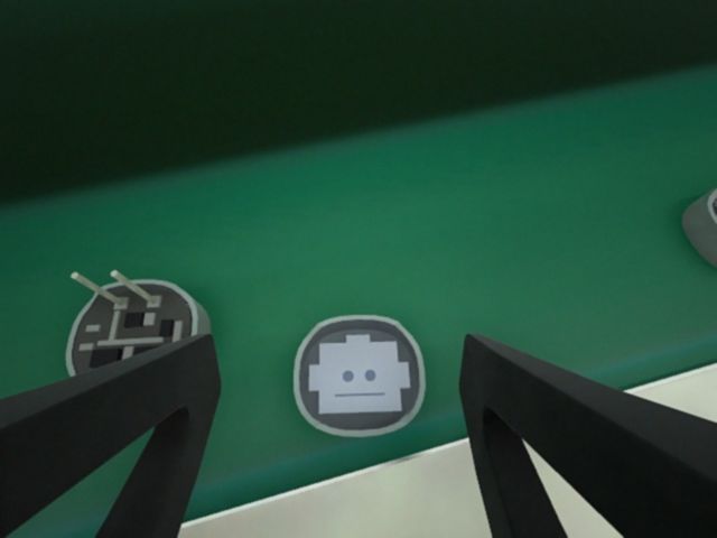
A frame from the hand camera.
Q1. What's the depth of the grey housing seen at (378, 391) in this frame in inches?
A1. 3.4

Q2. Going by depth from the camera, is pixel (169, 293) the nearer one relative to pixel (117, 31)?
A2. yes

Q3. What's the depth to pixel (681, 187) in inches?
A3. 4.6

